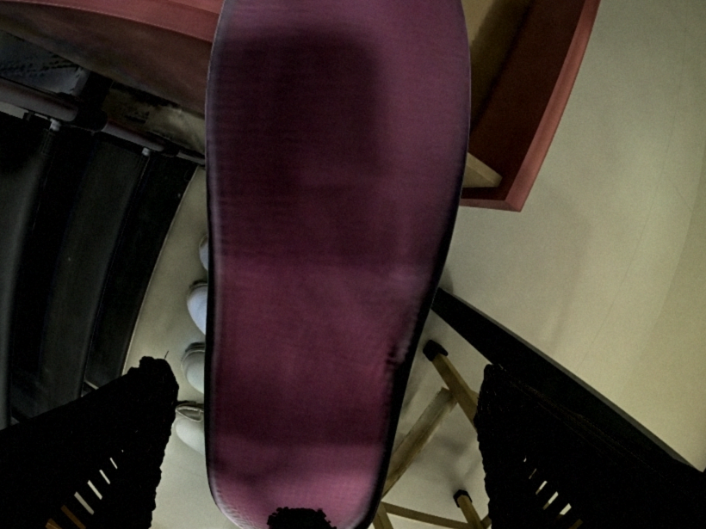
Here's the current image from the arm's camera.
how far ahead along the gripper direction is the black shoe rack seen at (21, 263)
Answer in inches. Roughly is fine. About 6 inches along the axis.
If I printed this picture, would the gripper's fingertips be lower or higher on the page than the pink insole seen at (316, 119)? The gripper's fingertips are lower in the picture.
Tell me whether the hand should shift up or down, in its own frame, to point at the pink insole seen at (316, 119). Shift up.
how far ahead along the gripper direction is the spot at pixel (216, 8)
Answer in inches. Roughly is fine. About 7 inches along the axis.
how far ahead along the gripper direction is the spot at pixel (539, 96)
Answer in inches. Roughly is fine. About 9 inches along the axis.
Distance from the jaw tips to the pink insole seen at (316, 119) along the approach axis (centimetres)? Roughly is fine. Roughly 3 centimetres.
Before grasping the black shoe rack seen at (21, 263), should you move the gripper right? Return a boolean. false
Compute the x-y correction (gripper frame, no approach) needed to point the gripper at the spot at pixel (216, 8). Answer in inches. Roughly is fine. Move the gripper 3 inches to the left and 6 inches up.
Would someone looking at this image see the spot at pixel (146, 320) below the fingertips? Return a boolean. False.
